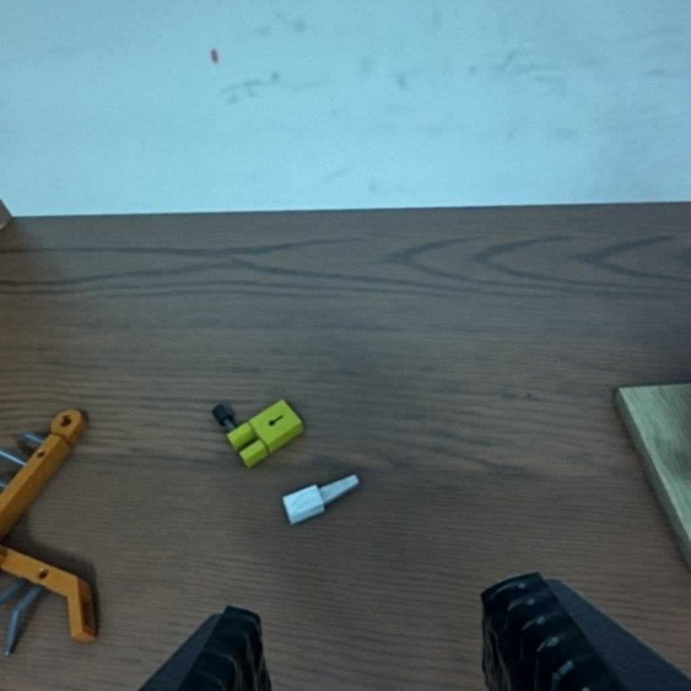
The picture puts the block located at (305,509) at a depth of 366 millimetres.
The picture puts the spot at pixel (69,470) at a depth of 424 millimetres.
The picture puts the lock located at (274,426) at a depth of 417 millimetres.
The picture puts the spot at pixel (501,553) at a depth of 347 millimetres.
The picture puts the spot at pixel (149,505) at a depth of 396 millimetres.
The picture puts the spot at pixel (621,328) at a depth of 470 millimetres.
Judging by eye, the spot at pixel (299,434) is 427 millimetres from the camera.
Between the spot at pixel (18,559) and the spot at pixel (673,245), the one that comes first in depth is the spot at pixel (18,559).
